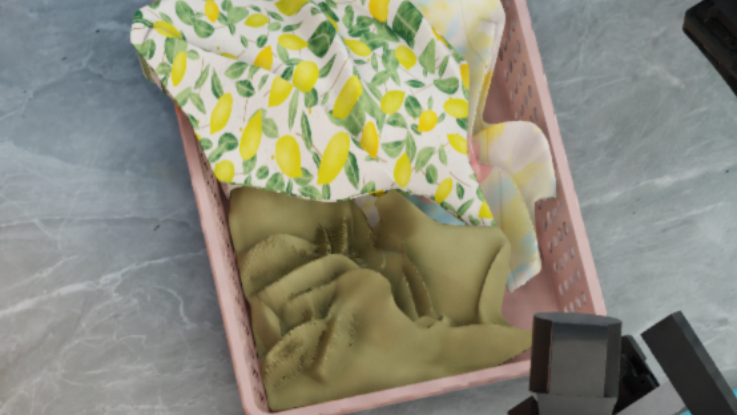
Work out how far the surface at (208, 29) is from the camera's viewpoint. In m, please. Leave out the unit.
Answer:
2.76
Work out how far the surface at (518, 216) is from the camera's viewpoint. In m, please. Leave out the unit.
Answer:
2.81
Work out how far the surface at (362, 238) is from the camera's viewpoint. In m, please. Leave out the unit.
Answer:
2.83
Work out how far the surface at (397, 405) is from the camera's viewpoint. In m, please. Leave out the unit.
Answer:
2.82
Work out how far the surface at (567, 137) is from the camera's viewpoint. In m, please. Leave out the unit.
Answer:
2.89
